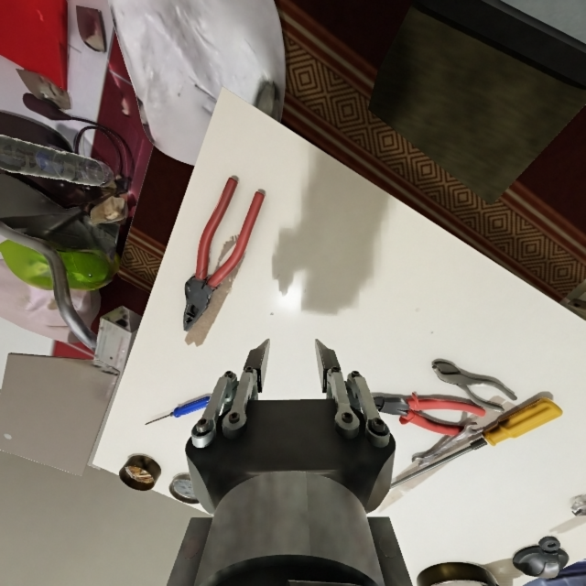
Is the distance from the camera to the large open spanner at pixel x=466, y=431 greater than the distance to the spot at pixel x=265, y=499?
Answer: Yes
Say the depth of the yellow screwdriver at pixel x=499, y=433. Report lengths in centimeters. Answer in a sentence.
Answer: The z-distance from the camera to the yellow screwdriver at pixel x=499, y=433 is 28.9 centimeters.
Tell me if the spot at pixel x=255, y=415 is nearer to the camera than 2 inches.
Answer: No
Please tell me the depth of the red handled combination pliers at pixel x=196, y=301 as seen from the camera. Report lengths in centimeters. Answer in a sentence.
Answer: The distance from the camera to the red handled combination pliers at pixel x=196, y=301 is 26.3 centimeters.
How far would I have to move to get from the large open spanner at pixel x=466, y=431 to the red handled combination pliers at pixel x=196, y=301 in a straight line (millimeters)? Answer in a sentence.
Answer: From the large open spanner at pixel x=466, y=431 to the red handled combination pliers at pixel x=196, y=301 it is 395 millimeters.
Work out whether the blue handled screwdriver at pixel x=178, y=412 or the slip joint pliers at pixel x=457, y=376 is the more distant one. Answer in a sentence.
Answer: As for the blue handled screwdriver at pixel x=178, y=412 and the slip joint pliers at pixel x=457, y=376, the farther away is the blue handled screwdriver.
